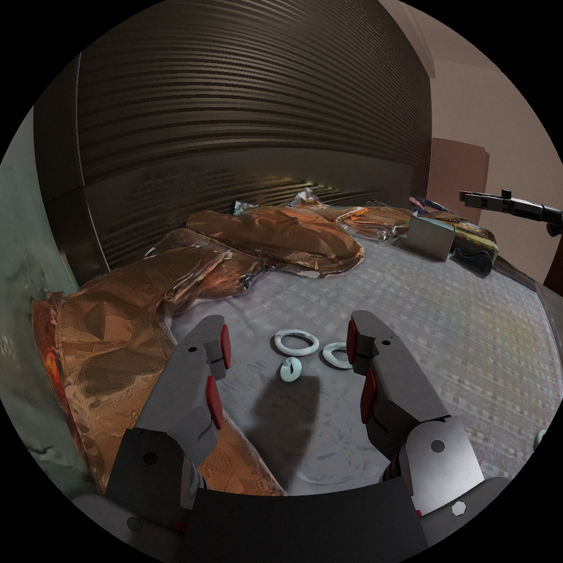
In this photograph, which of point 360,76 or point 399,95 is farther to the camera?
point 399,95

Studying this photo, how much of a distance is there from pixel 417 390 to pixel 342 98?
1.10 m

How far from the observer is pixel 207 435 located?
0.08m

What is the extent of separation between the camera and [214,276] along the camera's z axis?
0.32m

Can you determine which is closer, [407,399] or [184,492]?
[184,492]

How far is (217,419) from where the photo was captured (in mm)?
89

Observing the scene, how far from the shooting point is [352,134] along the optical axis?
32.24 inches

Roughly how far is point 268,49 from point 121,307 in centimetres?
82.1

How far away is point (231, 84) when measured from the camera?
1.287 feet

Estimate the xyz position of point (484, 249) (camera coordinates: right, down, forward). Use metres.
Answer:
(0.524, -0.082, 0.357)

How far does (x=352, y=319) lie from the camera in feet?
0.53

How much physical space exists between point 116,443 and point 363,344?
23.4 cm

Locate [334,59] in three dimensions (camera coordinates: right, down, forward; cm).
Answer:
(23.5, -99.5, 53.6)

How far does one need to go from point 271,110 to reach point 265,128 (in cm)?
7.3

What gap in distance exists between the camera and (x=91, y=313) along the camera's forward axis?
0.667 feet

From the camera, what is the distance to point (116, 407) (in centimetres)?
13.3

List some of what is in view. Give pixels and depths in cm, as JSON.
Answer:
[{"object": "pale oval ring", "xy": [293, 376], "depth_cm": 19.2}]

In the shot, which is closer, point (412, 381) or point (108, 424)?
point (412, 381)
